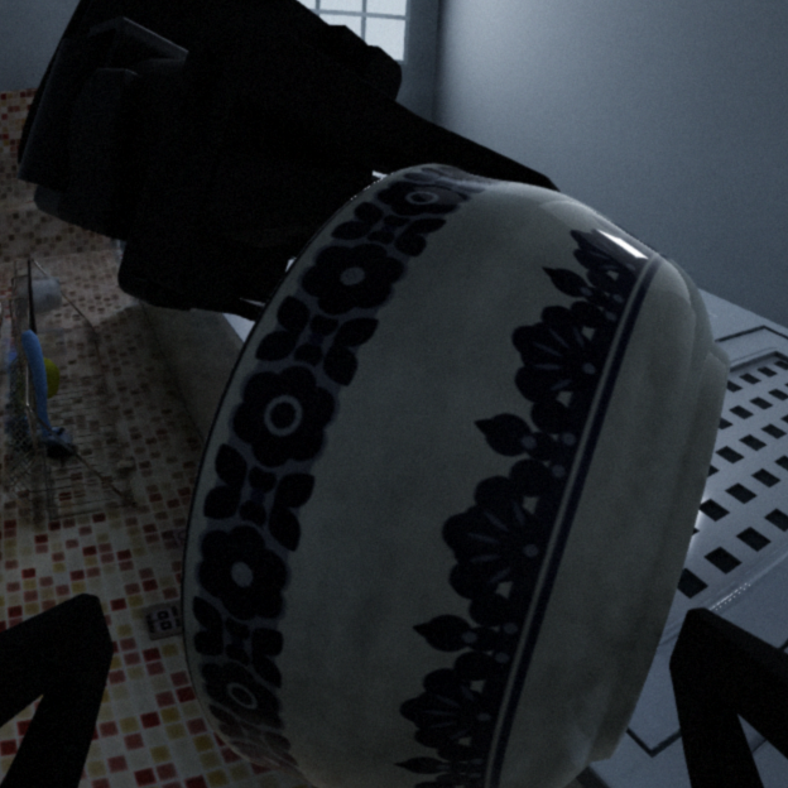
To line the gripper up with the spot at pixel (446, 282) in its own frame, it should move 0.7 cm to the right and 5.6 cm up.
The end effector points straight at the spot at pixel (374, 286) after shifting 0.4 cm to the left and 5.5 cm up.
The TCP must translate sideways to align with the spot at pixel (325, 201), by 1.7 cm to the left.
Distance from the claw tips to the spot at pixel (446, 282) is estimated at 5.9 cm.
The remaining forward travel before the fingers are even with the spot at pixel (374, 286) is 1.9 cm.
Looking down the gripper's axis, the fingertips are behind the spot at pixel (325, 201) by 7.4 cm.
